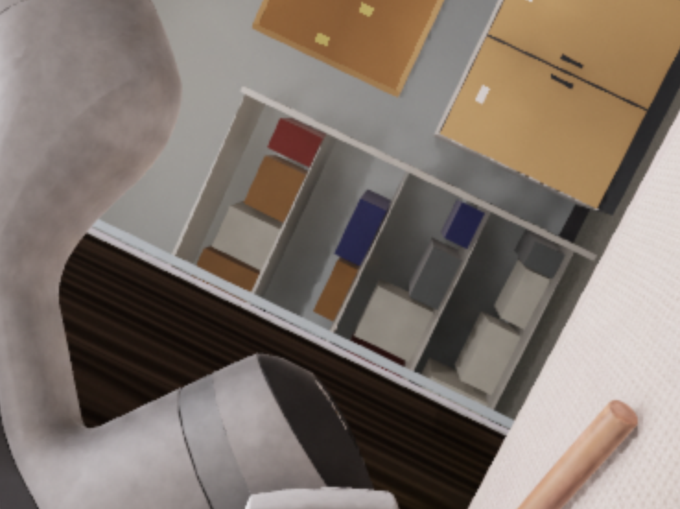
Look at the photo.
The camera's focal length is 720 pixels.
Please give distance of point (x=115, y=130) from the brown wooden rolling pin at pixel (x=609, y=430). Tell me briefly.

Around 17.2in, point to point.

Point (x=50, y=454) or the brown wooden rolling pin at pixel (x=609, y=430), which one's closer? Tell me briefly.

Closer: point (x=50, y=454)

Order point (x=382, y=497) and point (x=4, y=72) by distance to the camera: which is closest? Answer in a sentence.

Point (x=382, y=497) sits closer.

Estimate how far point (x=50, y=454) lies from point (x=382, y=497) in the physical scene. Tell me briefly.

Straight line: 6.6in.

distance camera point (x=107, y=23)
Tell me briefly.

Depth: 14.9in.

